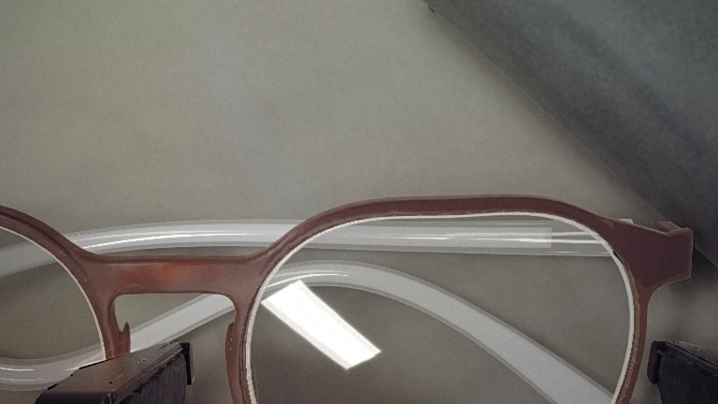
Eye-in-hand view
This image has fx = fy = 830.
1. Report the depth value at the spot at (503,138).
~0.131 meters
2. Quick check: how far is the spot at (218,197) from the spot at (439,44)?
~0.044 meters
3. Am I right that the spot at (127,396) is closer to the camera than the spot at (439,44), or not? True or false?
true
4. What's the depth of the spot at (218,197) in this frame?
~0.129 meters
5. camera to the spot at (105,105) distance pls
~0.134 meters
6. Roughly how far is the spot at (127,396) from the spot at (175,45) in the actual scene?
~0.073 meters
